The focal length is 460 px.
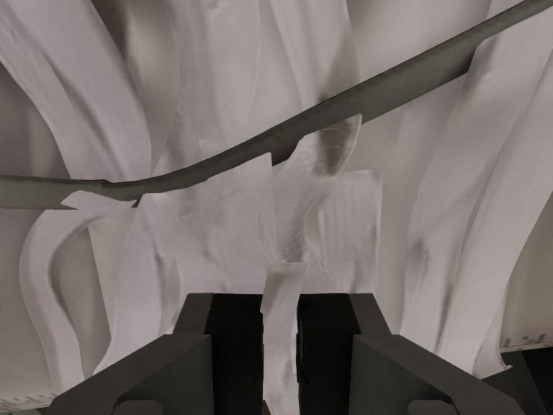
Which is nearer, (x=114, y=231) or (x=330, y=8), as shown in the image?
(x=330, y=8)

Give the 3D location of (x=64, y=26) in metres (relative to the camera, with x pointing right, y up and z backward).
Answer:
(-0.030, 0.026, -0.065)

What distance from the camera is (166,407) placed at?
0.217ft

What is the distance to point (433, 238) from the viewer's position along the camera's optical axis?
0.093 m

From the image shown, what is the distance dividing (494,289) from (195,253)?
7.1cm

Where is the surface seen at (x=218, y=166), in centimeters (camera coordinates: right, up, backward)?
(-1.0, 0.7, -7.7)

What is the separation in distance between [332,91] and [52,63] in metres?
0.042

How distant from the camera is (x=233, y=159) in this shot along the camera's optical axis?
2.99 inches

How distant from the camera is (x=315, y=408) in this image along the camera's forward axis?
0.257ft

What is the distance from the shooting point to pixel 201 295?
87 millimetres

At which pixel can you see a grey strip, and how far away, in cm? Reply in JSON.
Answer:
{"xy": [453, 61], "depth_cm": 6.7}

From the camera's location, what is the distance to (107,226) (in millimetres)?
103

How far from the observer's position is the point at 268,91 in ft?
0.249

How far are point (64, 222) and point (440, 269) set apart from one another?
0.085m

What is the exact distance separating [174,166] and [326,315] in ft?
0.122

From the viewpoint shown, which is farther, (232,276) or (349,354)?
(232,276)

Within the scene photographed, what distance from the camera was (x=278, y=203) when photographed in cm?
8.5
